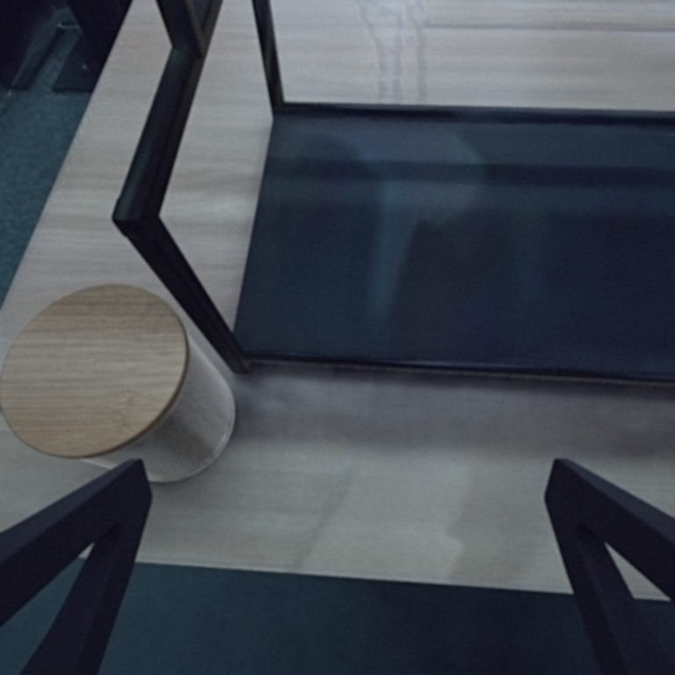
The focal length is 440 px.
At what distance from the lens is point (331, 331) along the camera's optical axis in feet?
0.806

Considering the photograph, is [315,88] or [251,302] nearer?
[251,302]

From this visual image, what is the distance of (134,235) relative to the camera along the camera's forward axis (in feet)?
0.433

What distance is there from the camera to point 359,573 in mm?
207

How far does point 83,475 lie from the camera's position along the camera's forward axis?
0.750 feet

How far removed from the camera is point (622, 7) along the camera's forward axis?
1.251ft

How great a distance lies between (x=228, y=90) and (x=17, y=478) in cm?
30.7

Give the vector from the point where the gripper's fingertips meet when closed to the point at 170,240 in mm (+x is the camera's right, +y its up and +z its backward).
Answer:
(-57, 66, -34)

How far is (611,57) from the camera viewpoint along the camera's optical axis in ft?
1.162

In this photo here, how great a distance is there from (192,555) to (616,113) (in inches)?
14.83

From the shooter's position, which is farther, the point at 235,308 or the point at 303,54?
the point at 303,54

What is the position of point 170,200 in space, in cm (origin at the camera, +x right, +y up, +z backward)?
(-11.6, 9.4, -30.4)

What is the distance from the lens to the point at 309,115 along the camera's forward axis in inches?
12.51

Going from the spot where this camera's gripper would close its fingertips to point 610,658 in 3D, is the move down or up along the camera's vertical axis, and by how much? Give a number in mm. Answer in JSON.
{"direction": "down", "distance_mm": 27}

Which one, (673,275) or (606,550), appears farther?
(673,275)

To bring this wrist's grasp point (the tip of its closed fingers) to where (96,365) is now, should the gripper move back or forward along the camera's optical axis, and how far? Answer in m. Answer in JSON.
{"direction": "forward", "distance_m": 0.053}

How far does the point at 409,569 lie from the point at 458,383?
9.7 cm

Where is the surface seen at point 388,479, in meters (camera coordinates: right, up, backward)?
(0.026, -0.072, -0.224)

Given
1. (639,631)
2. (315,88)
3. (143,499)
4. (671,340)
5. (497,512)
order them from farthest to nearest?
(315,88) → (671,340) → (497,512) → (143,499) → (639,631)

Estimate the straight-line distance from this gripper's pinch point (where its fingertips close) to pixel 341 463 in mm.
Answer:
122

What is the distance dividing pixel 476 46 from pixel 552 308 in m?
0.254

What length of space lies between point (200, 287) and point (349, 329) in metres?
0.096

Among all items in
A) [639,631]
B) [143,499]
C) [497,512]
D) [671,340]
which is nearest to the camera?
[639,631]

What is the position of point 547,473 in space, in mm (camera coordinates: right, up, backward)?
(106, -69, -223)

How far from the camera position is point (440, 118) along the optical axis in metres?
0.312

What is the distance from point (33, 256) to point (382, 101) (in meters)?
0.272

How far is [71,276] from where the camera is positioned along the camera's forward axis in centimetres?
28.0
